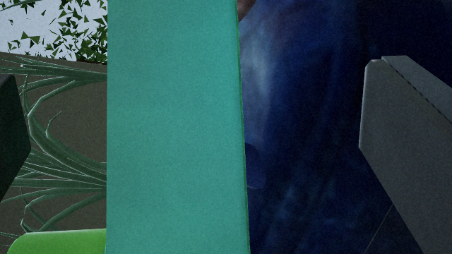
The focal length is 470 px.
Question: Moving forward 0.021 m along where it's aimed, does the hand stay short of the surface at (138,53)?
Answer: No

Question: The surface at (292,29) within 0.32 m of the fingers' ends?
Answer: Yes

Question: how to center the jaws on the surface at (155,94)? left or right, up or down, how much
(in m)
Answer: left: 0.007, up: 0.000

Question: In the approach direction, what's the distance between the fingertips and the surface at (155,94), in m?
Answer: 0.005

Question: The surface at (138,53) is the target. How far do I shift sideways and vertically to align, in m?
Answer: left: 0.010, up: 0.006

